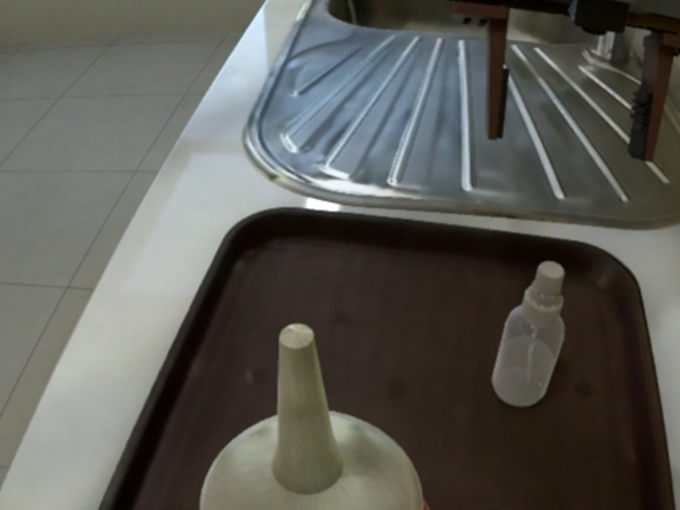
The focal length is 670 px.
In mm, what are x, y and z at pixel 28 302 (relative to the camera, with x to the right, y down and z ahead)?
(-886, 123, 1766)

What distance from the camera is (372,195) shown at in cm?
56.4

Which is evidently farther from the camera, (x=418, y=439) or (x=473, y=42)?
(x=473, y=42)

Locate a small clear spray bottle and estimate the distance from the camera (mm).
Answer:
[515, 369], 370 mm

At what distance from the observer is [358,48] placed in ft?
2.660

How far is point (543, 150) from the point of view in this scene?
24.61 inches

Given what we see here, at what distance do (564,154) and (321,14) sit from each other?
452mm

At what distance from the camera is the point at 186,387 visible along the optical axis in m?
0.394

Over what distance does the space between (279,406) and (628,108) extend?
72.5 cm

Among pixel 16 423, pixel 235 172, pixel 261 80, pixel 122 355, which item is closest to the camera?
pixel 122 355

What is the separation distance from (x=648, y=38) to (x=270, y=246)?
30.7 cm

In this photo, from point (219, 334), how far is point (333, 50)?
489 mm

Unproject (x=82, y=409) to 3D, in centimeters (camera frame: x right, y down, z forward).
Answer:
(-16.3, 9.5, 39.3)

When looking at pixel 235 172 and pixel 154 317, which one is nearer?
pixel 154 317

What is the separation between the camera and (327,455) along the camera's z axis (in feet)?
0.328

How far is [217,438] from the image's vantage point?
374 mm

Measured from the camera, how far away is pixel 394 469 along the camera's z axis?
11.2 cm

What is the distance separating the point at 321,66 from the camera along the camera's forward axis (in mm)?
771
